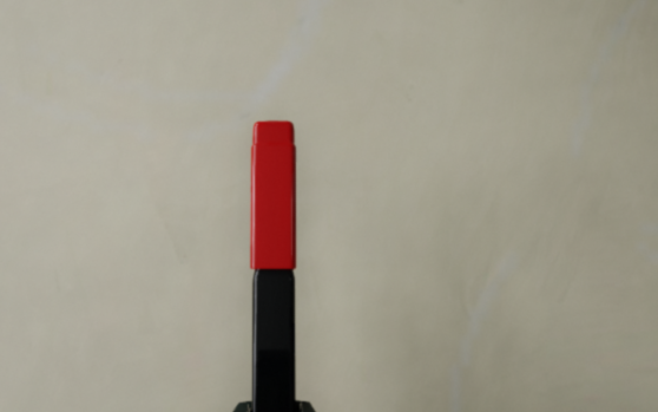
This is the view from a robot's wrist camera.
Input: What's the as-the-crow-flies distance from the black marker at column 282, row 357 to the red marker cap at column 278, row 227?
A) 1.5 cm
B) 2.9 cm
Output: B) 2.9 cm
Input: Give me the range from the camera to the red marker cap at column 278, row 227.
A) 19.2 cm
B) 10.7 cm
Output: B) 10.7 cm
Input: I'm wondering how far pixel column 294, row 170 is from pixel column 272, row 274.
Output: 2.5 cm
